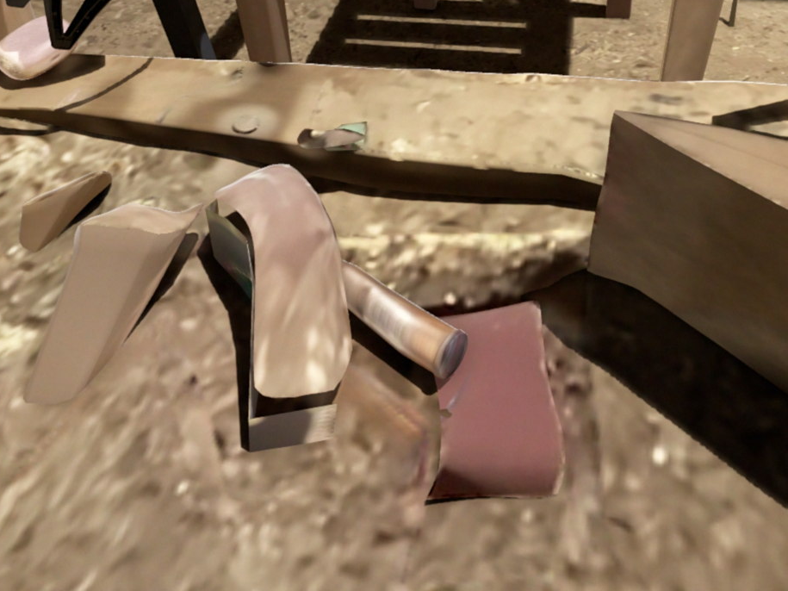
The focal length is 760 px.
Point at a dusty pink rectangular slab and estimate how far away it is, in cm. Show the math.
Location: (507, 408)
Opposite edges: (492, 309), (496, 496)
Apparent span = √((496 − 492)² + (496 − 309)²) = 187 px
Physical span ≈ 10.7 cm
Depth = focal length × physical span / apparent span = 760 × 10.7 / 187 = 43.5 cm
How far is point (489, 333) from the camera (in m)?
0.432
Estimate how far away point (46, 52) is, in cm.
58.2
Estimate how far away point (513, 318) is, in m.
0.433
